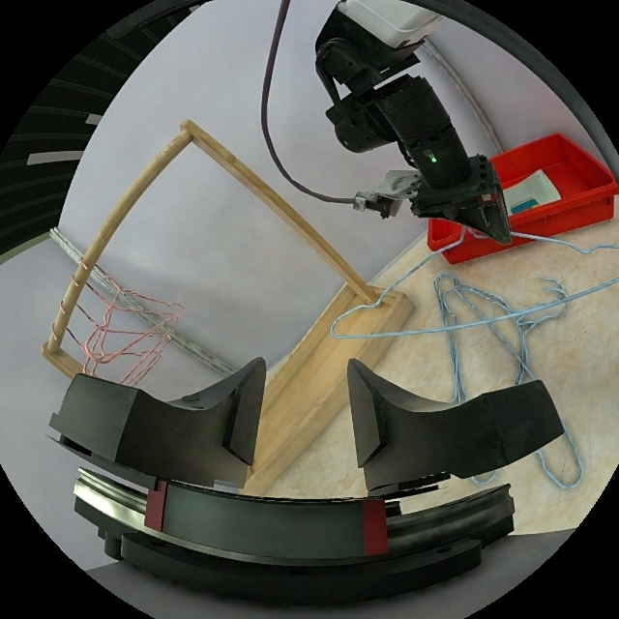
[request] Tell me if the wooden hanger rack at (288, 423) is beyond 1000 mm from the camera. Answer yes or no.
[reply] No.
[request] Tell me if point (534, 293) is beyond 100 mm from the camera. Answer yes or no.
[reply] Yes.
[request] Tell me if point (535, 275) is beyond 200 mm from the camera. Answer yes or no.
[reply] Yes.
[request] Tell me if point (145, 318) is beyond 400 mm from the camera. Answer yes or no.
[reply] Yes.
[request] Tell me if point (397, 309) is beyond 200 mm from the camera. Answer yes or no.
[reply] Yes.
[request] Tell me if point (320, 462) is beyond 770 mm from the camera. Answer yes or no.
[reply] No.
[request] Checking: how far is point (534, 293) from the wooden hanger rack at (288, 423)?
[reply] About 583 mm.
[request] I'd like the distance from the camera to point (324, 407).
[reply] About 436 mm.
